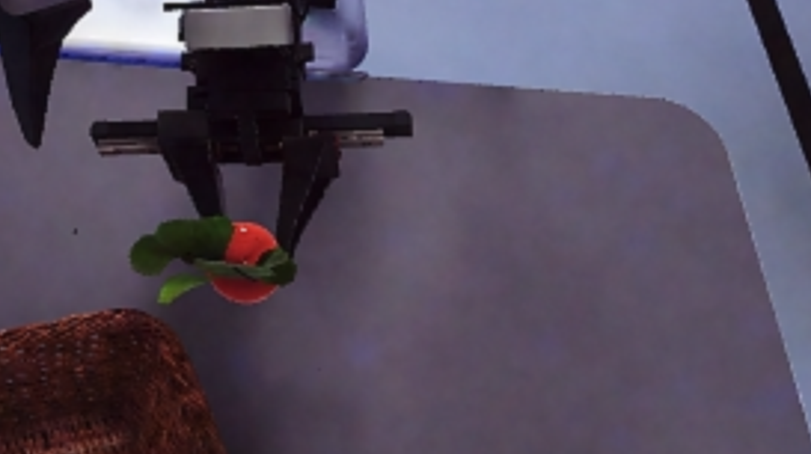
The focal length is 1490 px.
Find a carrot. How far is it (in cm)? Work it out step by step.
Location: (230, 271)
Endpoints: (130, 259), (290, 259)
Size in pixels = 290 - 130 = 160 px
Physical size ≈ 8.3 cm
Distance = focal length × physical size / size in pixels = 1490 × 8.3 / 160 = 77.3 cm
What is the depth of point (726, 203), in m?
1.129
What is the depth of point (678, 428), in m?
1.000
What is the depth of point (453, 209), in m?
1.059
